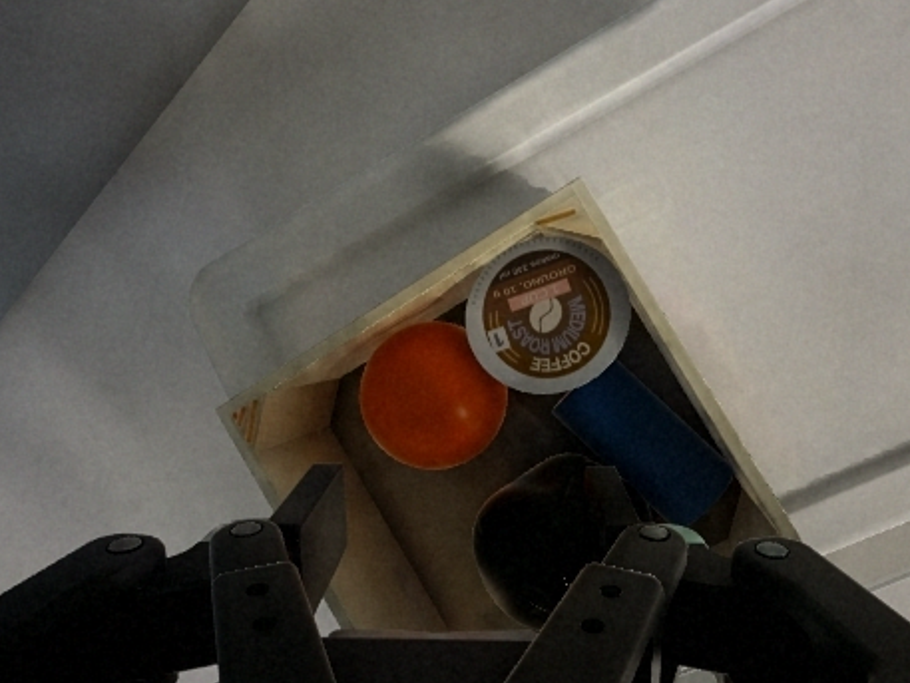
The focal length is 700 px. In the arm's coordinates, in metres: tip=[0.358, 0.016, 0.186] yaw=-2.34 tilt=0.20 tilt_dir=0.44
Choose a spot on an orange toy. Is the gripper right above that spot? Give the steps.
Orange toy: at (449, 387)
Where the gripper would land: (524, 420)
Offset right in the image ≈ -0.016 m
Offset up in the image ≈ 0.019 m
Image right, in the arm's axes = (cos(yaw), sin(yaw)) = (cos(-2.34), sin(-2.34)) = (-0.696, -0.718)
Image up, in the arm's axes = (-sin(yaw), cos(yaw)) = (0.718, -0.696)
Move = offset right × image right + offset up × image up = -0.016 × (-0.696, -0.718) + 0.019 × (0.718, -0.696) = (0.025, -0.002) m
Goal = tip + move = (0.358, 0.016) + (0.025, -0.002) = (0.383, 0.014) m
Distance to move = √(0.025² + (-0.002)²) = 0.025 m
Lined up (within 0.02 m)? 0.025 ≥ 0.02, so no
